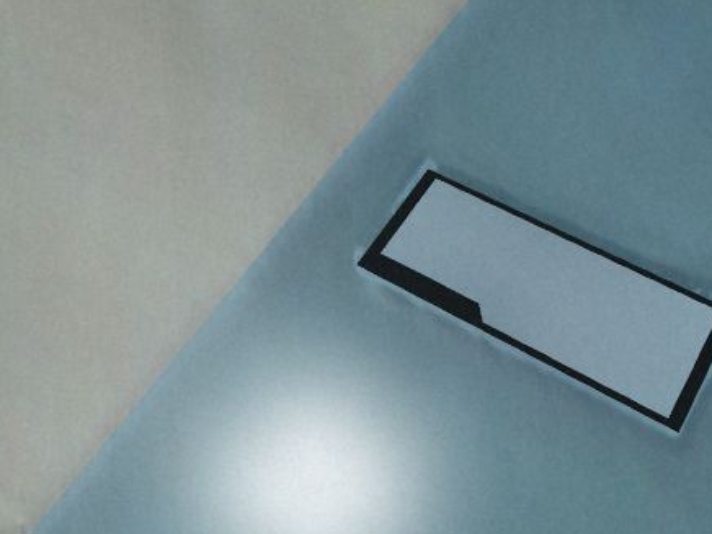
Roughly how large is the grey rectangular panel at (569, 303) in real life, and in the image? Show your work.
Physical size ≈ 25.8 cm
Endpoints: (393, 215), (707, 372)
Size in pixels = sqrt((707 - 393)^2 + (372 - 215)^2) = 351 px
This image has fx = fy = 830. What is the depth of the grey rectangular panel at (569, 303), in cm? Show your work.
Depth = focal length * physical size / size in pixels = 830 * 25.8 / 351 = 61.0 cm
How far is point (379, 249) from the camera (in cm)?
62.6
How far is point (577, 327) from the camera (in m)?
0.585
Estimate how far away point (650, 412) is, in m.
0.552
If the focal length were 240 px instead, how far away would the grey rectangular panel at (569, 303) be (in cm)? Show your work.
Depth = focal length * physical size / size in pixels = 240 * 25.8 / 351 = 17.6 cm
